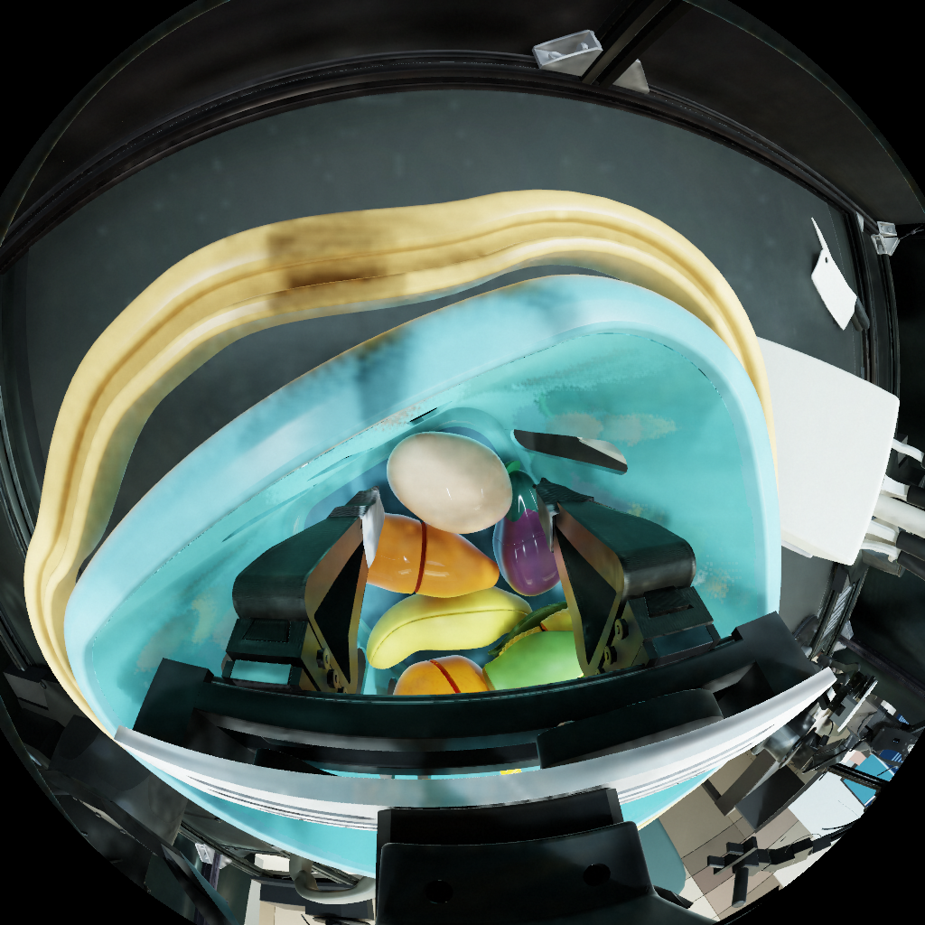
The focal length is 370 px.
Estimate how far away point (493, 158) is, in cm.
14.6
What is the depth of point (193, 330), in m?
0.036
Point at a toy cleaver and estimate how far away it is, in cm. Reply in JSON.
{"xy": [829, 283], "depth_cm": 20.1}
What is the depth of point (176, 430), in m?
0.148
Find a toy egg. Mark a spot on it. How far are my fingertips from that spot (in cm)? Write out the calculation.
Where the fingertips would meet: at (457, 492), depth ≈ 15.4 cm
Toy egg: at (457, 466), depth ≈ 13.9 cm
Forward = object depth − fingertip depth = 13.9 − 15.4 = -1.5 cm
Right of the fingertips ≈ 0.0 cm
Down from the fingertips ≈ -1.1 cm
Straight-line distance = √(forward² + right² + down²) = √((-1.5)² + 0.0² + (-1.1)²) = 1.9 cm
